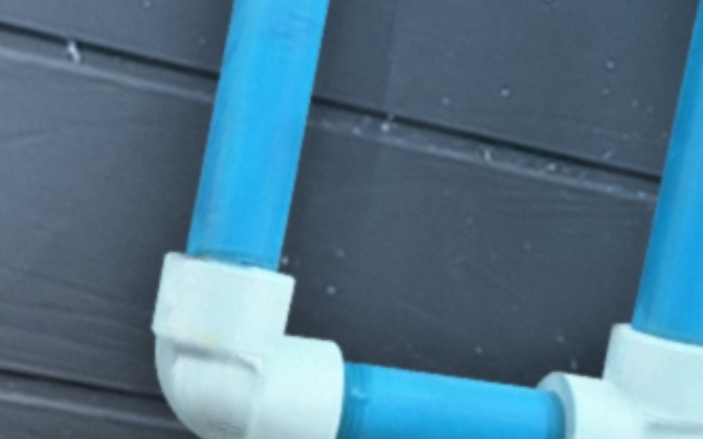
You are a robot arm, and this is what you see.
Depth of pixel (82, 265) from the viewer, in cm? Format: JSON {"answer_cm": 34.0}
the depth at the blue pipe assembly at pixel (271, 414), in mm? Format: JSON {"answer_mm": 313}
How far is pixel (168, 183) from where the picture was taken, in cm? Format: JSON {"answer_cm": 34.6}
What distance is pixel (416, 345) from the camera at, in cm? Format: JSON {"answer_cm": 36.0}
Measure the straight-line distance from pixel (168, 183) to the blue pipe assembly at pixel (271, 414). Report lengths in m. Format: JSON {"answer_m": 0.066}
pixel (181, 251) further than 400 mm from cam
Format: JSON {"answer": false}
